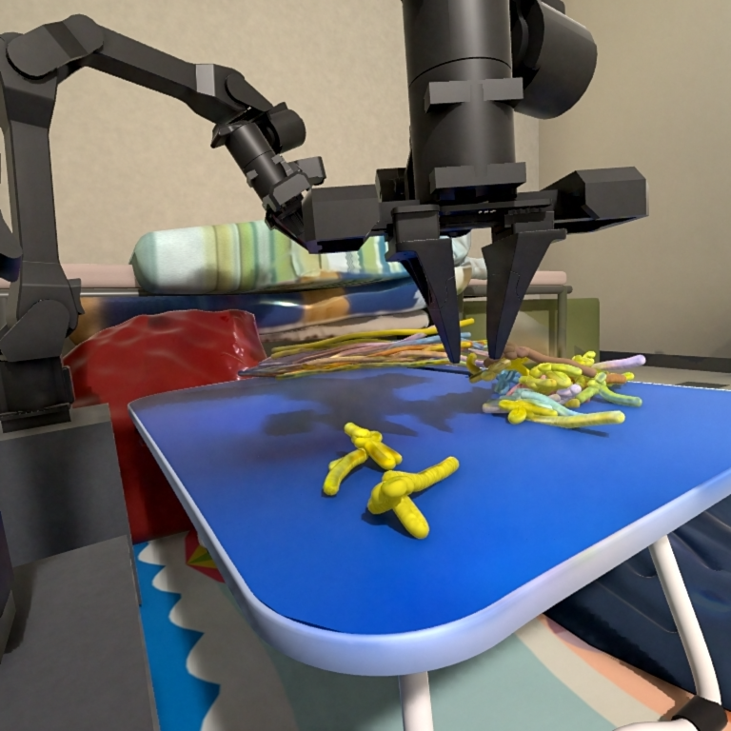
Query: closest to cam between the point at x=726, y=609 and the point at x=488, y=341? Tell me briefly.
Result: Looks like the point at x=488, y=341.
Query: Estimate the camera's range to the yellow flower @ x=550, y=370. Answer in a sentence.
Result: The depth is 0.369 m.
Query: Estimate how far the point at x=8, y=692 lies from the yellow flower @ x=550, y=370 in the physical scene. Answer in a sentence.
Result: I'd say 0.355 m.
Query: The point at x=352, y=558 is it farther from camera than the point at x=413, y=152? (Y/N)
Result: N
